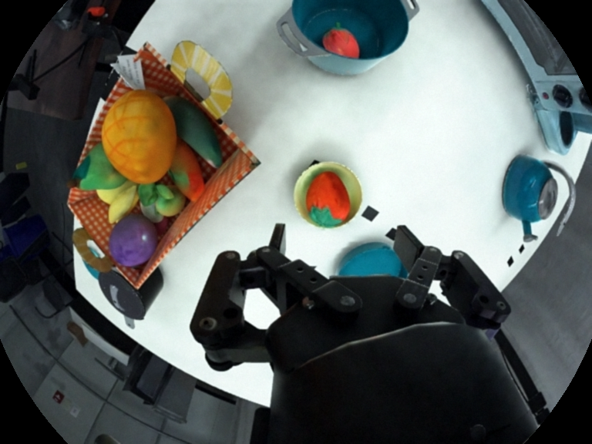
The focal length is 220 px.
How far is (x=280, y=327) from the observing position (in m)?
0.071

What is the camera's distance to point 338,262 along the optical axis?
1.067 ft

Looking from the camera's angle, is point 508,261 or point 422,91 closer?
point 422,91

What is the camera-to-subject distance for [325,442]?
24mm

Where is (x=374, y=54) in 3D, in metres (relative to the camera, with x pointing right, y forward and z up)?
(0.097, 0.205, 0.208)

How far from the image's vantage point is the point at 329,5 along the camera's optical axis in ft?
0.576

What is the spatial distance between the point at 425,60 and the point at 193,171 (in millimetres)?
341

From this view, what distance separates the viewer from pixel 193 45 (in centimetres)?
11.9

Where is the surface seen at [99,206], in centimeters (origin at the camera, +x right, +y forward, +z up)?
(-30.8, 24.6, 2.4)

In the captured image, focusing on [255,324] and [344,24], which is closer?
[344,24]

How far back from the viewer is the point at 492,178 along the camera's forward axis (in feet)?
0.834

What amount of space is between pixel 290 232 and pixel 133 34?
0.421m

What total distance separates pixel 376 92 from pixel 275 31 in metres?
0.151

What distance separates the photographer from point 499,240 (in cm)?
29.7

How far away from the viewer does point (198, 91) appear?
23.4 centimetres

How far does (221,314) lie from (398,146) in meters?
0.275

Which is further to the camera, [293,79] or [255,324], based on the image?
[255,324]
